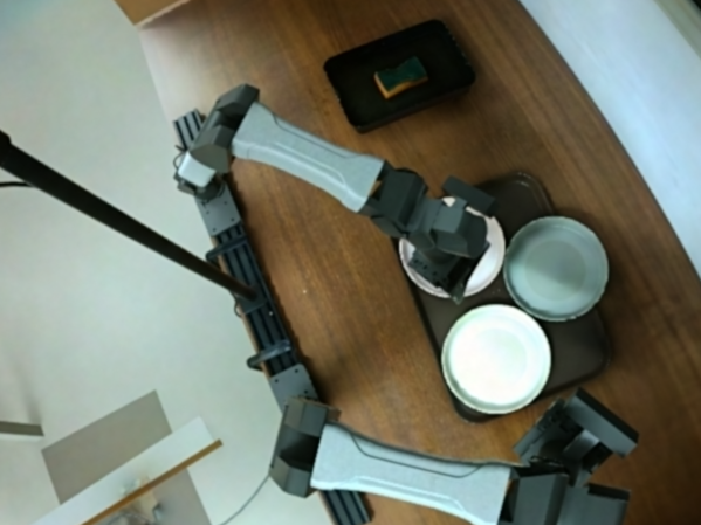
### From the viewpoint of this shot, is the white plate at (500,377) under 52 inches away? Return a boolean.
true

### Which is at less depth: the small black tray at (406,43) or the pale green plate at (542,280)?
the pale green plate

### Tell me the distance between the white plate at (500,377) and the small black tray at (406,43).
27.6 inches

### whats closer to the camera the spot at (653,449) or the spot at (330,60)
the spot at (653,449)

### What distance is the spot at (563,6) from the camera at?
39.5 inches

